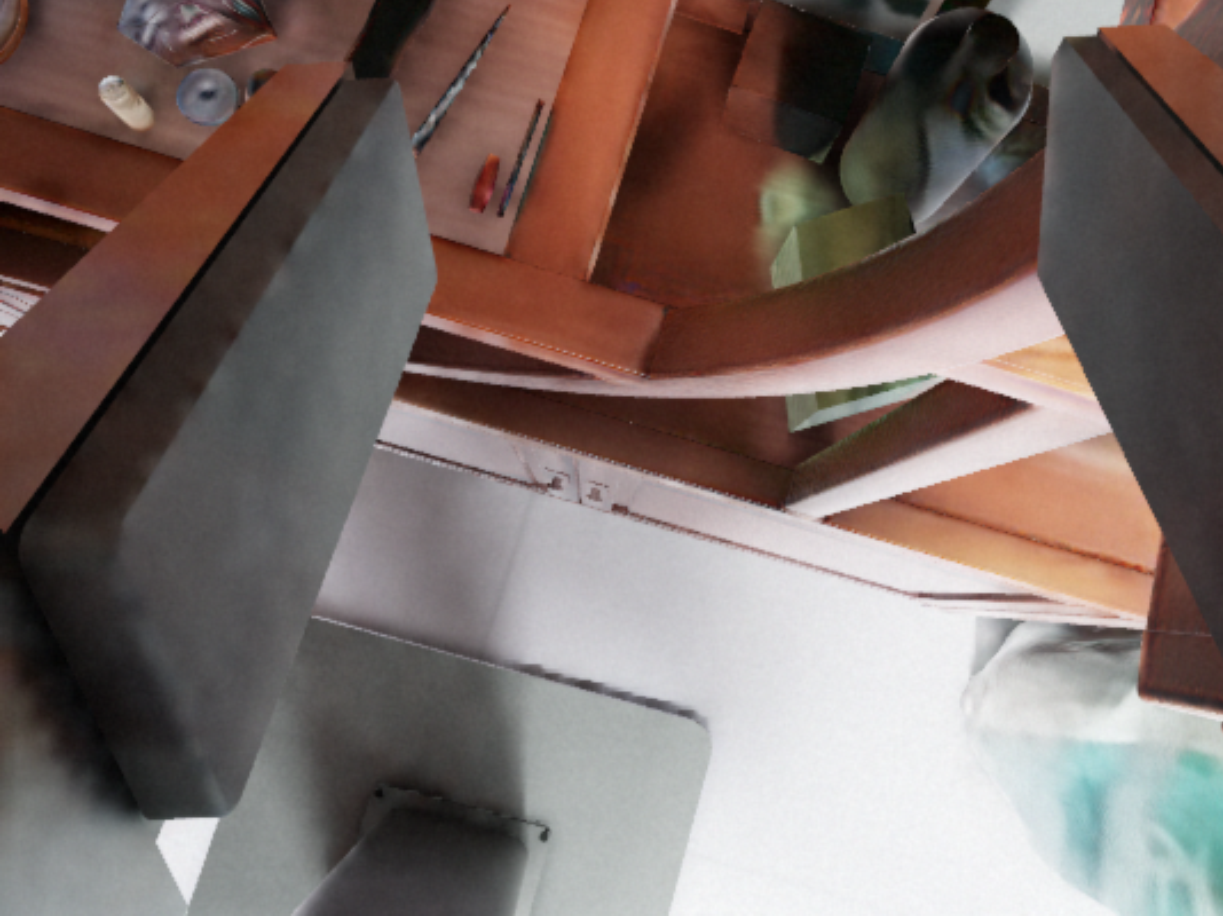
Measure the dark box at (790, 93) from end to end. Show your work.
True size ≈ 9.4 cm
Edge pixels: (771, 146), (818, 18)
Size in the image = sqrt((818 - 771)^2 + (146 - 18)^2) = 136 px
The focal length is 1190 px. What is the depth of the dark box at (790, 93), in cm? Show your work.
Distance = focal length * true size / size in the image = 1190 * 9.4 / 136 = 82.2 cm
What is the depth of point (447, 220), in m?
0.471
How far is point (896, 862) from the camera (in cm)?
134.4
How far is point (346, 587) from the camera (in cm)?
132.8
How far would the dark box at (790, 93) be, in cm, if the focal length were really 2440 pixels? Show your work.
Distance = focal length * true size / size in the image = 2440 * 9.4 / 136 = 168.6 cm
